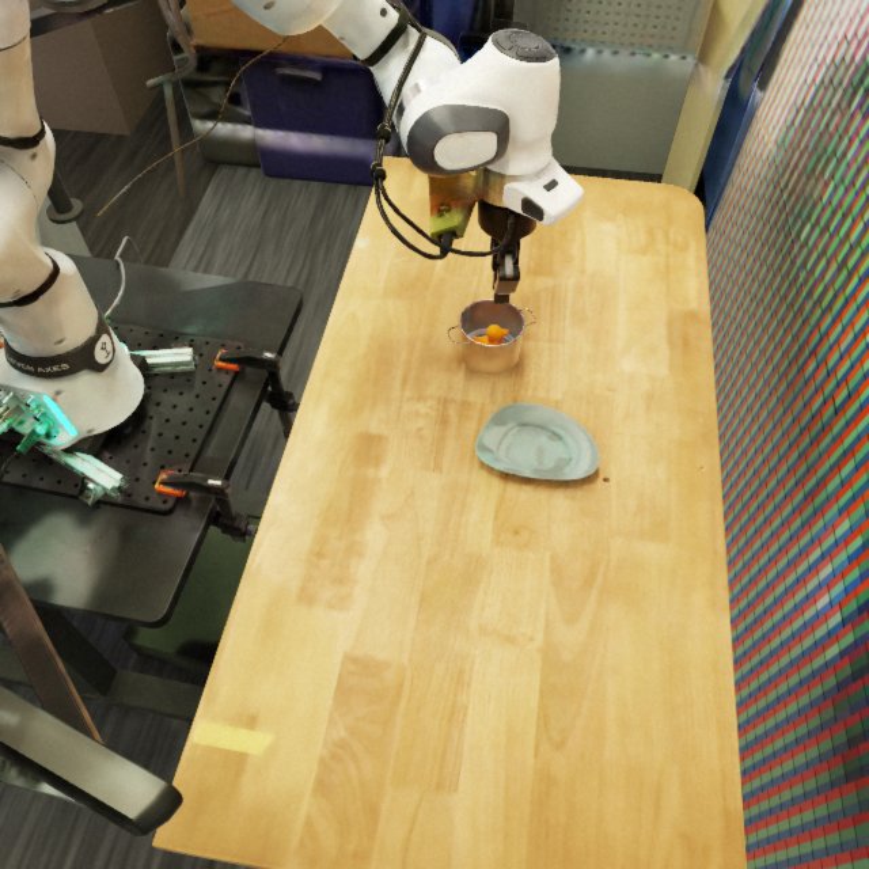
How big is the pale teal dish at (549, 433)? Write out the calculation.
True size ≈ 16.5 cm
Edge pixels: (480, 430), (600, 454)
Size in the image = √((600 - 480)² + (454 - 430)²) = 122 px
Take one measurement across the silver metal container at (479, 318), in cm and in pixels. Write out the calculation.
True size ≈ 9.8 cm
Edge pixels: (459, 321), (519, 348)
Size in the image = √((519 - 459)² + (348 - 321)²) = 66 px
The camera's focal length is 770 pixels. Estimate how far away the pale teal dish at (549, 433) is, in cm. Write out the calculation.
Depth = focal length · true size / size in the image = 770 · 16.5 / 122 = 104.1 cm
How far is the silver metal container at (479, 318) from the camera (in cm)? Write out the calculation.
Depth = focal length · true size / size in the image = 770 · 9.8 / 66 = 114.3 cm
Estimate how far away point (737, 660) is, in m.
1.476
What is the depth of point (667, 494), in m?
1.030
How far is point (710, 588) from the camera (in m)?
0.951
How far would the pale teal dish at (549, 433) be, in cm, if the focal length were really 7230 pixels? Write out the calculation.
Depth = focal length · true size / size in the image = 7230 · 16.5 / 122 = 977.8 cm
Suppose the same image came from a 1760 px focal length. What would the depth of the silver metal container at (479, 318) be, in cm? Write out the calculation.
Depth = focal length · true size / size in the image = 1760 · 9.8 / 66 = 261.3 cm
